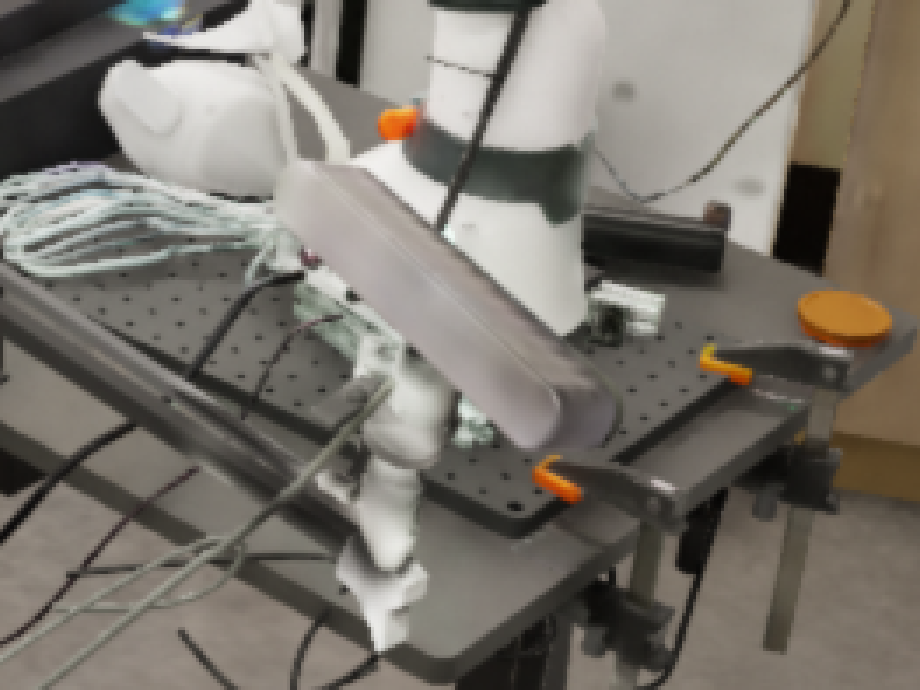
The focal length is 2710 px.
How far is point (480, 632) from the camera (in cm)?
164.3
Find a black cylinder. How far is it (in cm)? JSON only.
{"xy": [645, 243], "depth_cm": 203.6}
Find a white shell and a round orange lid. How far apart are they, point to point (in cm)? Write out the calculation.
White shell: pixel (204, 106), depth ≈ 204.8 cm
Round orange lid: pixel (855, 309), depth ≈ 199.6 cm
Gap in the image plane ≈ 50.3 cm
Depth gap = 204.8 - 199.6 = 5.2 cm
Straight-line distance = √(gap in the image plane² + depth gap²) = √(50.3² + 5.2²) = 50.6 cm
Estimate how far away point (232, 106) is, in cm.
204.9
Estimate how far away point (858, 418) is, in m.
3.27
